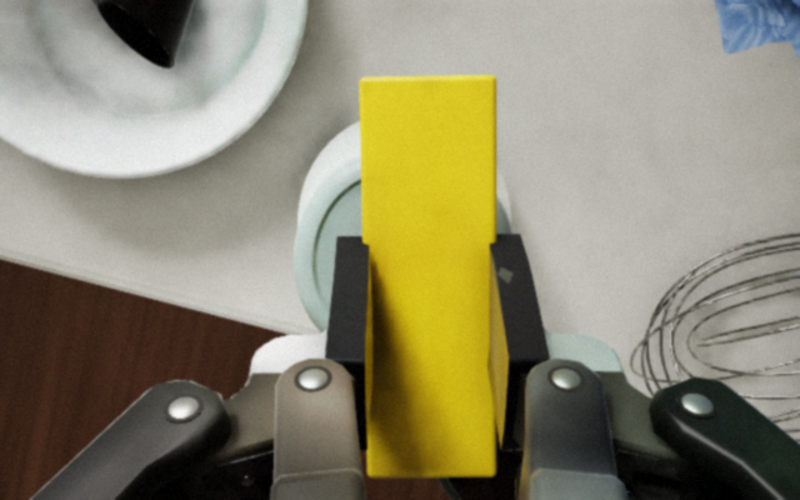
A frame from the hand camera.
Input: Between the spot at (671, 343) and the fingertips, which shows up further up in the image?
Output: the fingertips
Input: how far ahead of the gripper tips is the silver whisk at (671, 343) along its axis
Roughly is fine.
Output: 10cm
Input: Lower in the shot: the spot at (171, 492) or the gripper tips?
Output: the spot at (171, 492)
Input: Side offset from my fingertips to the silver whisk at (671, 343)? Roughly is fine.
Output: right by 10cm
